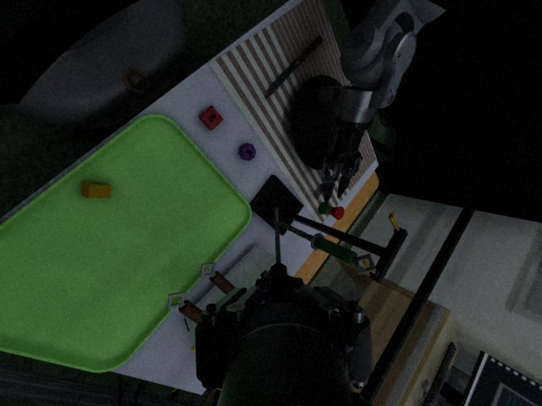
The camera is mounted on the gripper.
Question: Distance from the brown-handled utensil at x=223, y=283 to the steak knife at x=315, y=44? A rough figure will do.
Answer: 51 cm

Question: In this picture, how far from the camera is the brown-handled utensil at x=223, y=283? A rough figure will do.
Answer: 35 cm

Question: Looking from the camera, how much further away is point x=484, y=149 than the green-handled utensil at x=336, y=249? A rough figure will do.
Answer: 86 cm

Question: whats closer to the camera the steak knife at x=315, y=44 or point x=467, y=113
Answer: The steak knife at x=315, y=44

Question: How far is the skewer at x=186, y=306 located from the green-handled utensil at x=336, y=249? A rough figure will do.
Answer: 24 cm

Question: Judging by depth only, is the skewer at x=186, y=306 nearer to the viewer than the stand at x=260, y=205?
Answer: Yes

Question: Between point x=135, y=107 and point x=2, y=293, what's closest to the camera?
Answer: Point x=2, y=293

